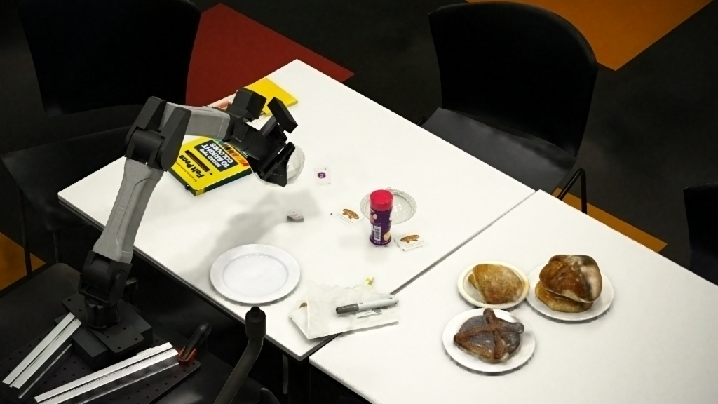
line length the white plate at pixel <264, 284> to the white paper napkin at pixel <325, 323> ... 0.6 ft
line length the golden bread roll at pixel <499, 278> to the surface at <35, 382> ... 3.1 ft
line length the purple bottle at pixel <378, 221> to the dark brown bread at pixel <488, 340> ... 1.3 ft
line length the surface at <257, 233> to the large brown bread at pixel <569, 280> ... 2.3 ft
